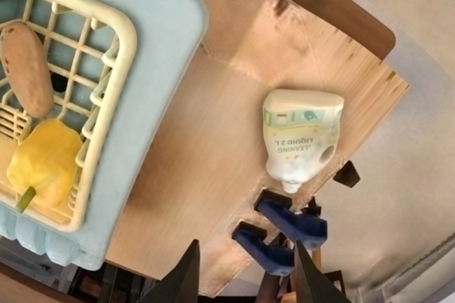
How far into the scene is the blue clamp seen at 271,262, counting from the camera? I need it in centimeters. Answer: 31.7 cm
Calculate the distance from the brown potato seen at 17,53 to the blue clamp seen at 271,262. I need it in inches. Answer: 11.5 in
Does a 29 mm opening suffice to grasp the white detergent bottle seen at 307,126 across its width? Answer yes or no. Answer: No
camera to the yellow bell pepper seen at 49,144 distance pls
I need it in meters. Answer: 0.182 m
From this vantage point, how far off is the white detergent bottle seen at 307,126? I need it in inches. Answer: 9.2 in
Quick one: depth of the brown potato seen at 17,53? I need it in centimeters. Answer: 15.3 cm
